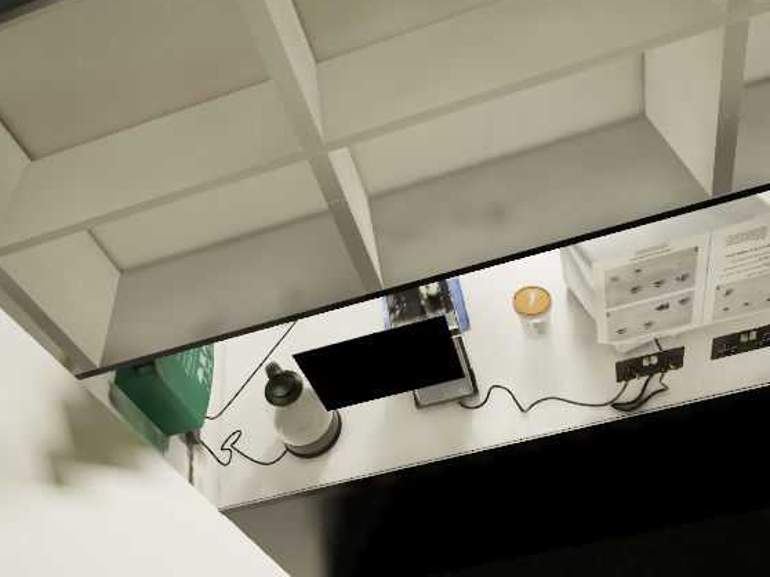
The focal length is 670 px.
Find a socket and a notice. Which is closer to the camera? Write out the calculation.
Socket: pixel (623, 369), depth ≈ 147.2 cm
Notice: pixel (665, 296), depth ≈ 130.5 cm
Depths: 130.5 < 147.2
Closer to the camera: notice
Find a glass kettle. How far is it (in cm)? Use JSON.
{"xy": [312, 424], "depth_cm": 172.3}
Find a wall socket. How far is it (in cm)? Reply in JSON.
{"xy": [729, 344], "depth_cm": 143.1}
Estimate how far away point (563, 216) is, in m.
1.203
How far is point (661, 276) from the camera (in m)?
1.263
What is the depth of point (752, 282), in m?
1.295
